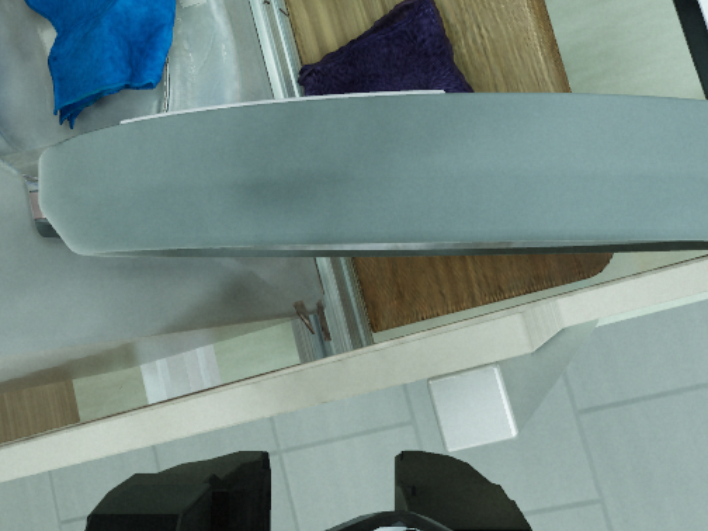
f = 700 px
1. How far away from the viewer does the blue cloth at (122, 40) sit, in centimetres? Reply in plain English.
The range from the camera to the blue cloth at (122, 40) is 39.7 centimetres.
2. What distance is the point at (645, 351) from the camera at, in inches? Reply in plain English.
From where the picture was taken, the point at (645, 351) is about 47.7 inches away.
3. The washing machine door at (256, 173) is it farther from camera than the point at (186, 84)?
No
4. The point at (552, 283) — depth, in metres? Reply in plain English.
In camera coordinates, the point at (552, 283) has a depth of 0.435 metres.
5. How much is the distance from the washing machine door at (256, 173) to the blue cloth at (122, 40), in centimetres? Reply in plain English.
The Euclidean distance from the washing machine door at (256, 173) to the blue cloth at (122, 40) measures 31.1 centimetres.
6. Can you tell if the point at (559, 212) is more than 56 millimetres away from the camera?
Yes
